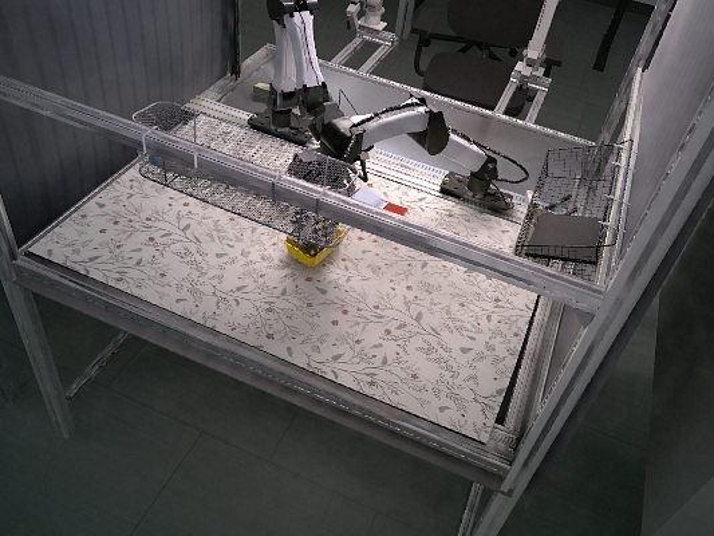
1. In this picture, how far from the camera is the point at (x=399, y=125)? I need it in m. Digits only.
1.39
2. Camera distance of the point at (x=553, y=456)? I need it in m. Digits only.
1.10
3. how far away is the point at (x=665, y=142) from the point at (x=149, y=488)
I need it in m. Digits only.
1.62
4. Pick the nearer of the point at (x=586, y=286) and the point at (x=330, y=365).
point at (x=586, y=286)
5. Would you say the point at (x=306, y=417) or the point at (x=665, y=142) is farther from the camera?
point at (x=306, y=417)
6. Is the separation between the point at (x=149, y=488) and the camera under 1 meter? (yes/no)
no
